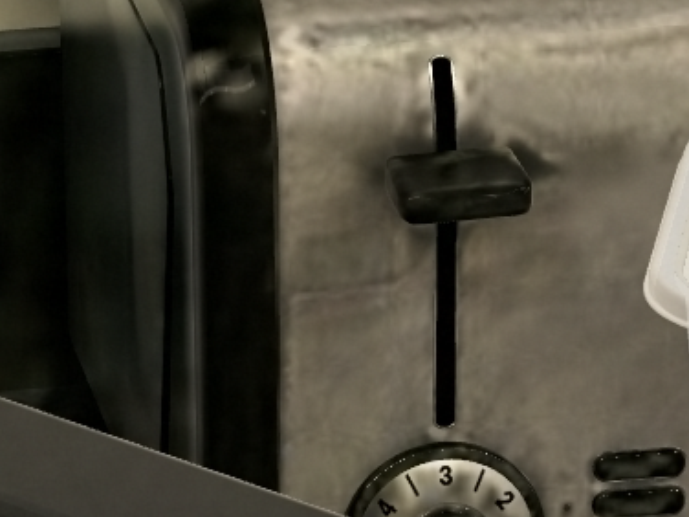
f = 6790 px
**How far apart, point to point, are the spot at [286, 329] and the spot at [261, 252] in centimeters?**
2 cm

**How far apart, point to point, are the spot at [147, 44] and the spot at [52, 490] in centimeters?**
100 cm

**How far apart, point to point, are the spot at [180, 270] and the spot at [528, 211] in centimeters?**
9 cm

**For this image, determine the depth of the spot at [528, 211]. [centimeters]**
169 cm

**From the camera, how far is the spot at [688, 497] in centimeters?**
173 cm

**what's the gap in depth from the spot at [52, 490] to the spot at [286, 329]
[centimeters]**
96 cm

**Estimate the camera's range to the spot at [147, 44]. [centimeters]**
174 cm

**Depth reading at the spot at [180, 270] in centimeters?**
172 cm

